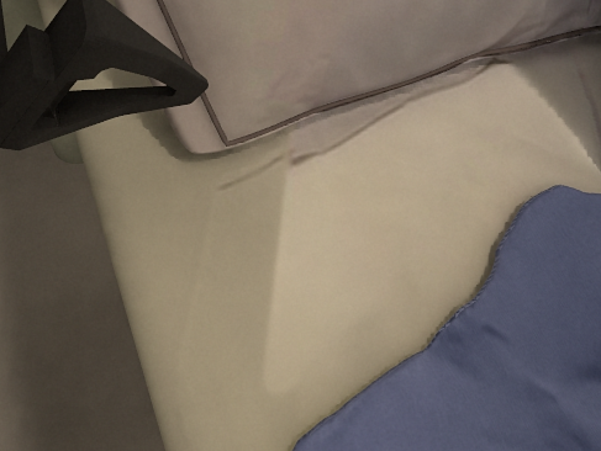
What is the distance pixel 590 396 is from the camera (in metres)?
0.31

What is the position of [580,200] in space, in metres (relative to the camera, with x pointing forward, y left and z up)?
(0.379, -0.188, 0.018)

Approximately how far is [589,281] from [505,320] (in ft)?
0.21

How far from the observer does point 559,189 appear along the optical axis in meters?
0.38

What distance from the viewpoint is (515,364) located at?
0.32 m

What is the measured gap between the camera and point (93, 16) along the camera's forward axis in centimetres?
14.9

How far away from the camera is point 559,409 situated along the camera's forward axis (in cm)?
30.5

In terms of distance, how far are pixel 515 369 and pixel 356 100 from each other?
20.0 centimetres

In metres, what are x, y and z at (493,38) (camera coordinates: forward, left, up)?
(0.410, -0.145, 0.143)

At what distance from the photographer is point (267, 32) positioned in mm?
345

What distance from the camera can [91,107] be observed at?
0.649 feet

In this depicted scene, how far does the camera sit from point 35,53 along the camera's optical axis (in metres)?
0.16

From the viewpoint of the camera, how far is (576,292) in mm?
342

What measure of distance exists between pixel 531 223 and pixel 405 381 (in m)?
0.14

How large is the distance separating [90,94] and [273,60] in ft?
0.56

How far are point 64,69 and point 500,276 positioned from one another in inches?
11.00

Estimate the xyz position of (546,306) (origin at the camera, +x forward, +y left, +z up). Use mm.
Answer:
(335, -144, -47)
